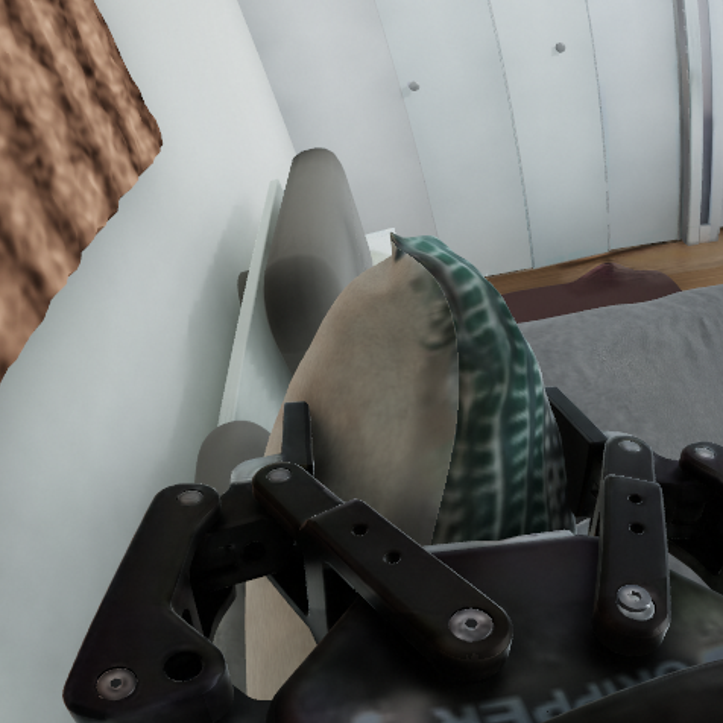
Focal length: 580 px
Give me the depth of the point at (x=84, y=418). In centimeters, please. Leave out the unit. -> 59.1
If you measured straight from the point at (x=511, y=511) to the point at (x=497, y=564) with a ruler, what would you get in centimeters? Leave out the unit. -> 3.5
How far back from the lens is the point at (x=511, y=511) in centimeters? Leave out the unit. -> 12.7
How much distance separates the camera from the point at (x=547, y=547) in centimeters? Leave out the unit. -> 9.6
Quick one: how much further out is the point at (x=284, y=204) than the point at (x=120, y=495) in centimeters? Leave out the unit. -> 35.3
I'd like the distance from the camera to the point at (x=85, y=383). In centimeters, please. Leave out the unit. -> 60.9
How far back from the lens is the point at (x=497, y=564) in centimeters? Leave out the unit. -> 9.3
